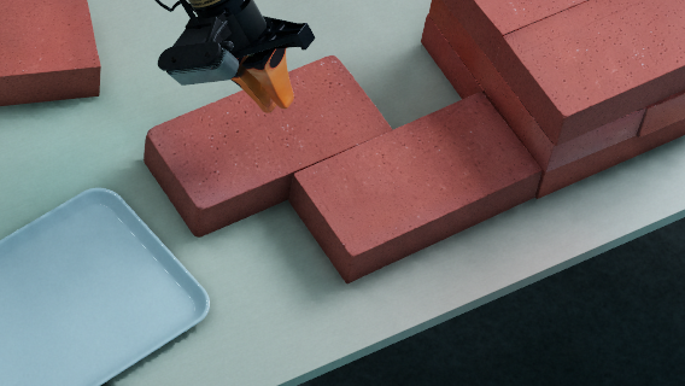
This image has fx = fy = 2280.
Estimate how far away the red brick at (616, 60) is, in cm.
243.2
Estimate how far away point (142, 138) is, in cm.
244.1
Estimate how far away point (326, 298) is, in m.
2.33
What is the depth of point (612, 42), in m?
2.38
